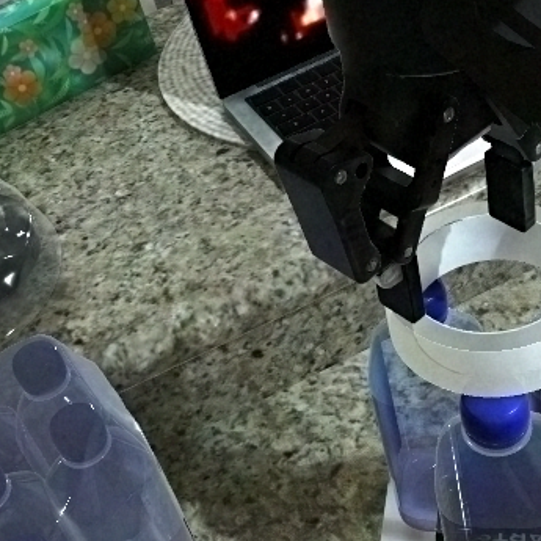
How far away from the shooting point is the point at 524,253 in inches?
19.40

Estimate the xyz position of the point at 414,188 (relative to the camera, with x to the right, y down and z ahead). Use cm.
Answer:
(5.3, -3.0, 36.8)

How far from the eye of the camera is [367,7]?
31.8 cm

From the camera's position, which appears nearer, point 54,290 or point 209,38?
point 54,290

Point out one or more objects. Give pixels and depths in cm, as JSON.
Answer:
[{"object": "white tape roll", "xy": [529, 355], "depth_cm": 42.3}]

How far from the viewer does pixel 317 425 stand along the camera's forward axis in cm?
76.8

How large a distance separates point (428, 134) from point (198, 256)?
41.9cm

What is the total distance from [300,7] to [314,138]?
55.5cm

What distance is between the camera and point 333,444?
75.2 cm

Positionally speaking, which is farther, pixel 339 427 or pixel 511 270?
pixel 511 270

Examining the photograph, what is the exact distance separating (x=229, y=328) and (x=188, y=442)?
11.4cm

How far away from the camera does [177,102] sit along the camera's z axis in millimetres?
917

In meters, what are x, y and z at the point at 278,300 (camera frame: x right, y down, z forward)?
(0.006, 0.021, 0.728)

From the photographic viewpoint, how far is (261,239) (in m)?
0.760

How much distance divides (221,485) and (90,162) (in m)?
0.315

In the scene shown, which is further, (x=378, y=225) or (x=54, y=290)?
(x=54, y=290)

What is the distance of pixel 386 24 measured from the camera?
318 mm

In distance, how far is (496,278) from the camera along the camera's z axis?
0.828 metres
